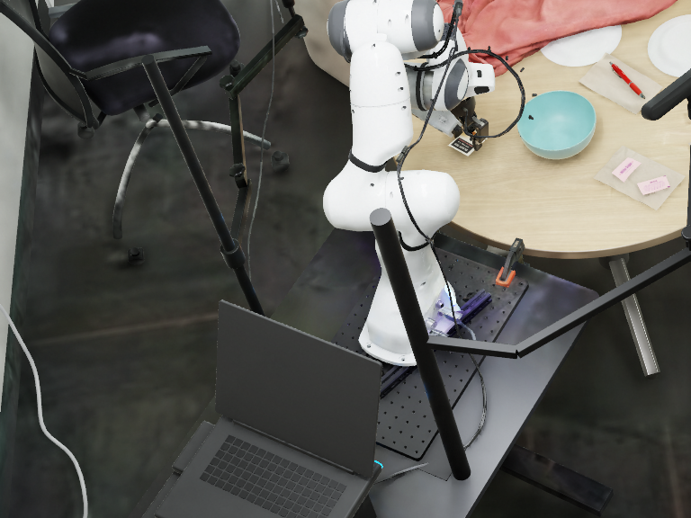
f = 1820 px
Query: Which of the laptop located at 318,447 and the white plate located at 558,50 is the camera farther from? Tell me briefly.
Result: the white plate
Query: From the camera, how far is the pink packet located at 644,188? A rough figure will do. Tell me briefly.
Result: About 386 centimeters.
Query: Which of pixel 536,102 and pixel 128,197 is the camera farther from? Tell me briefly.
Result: Farther: pixel 128,197
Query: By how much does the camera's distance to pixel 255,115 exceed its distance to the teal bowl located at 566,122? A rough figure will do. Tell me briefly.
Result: 122 centimeters more distance.
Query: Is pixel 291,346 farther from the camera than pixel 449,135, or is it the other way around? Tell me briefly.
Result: Pixel 449,135 is deeper.
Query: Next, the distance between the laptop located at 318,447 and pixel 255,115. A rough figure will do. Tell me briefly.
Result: roughly 201 centimeters
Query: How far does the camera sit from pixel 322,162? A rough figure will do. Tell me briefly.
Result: It's roughly 507 centimeters from the lens.
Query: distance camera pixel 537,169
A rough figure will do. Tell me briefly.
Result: Its depth is about 396 centimeters.
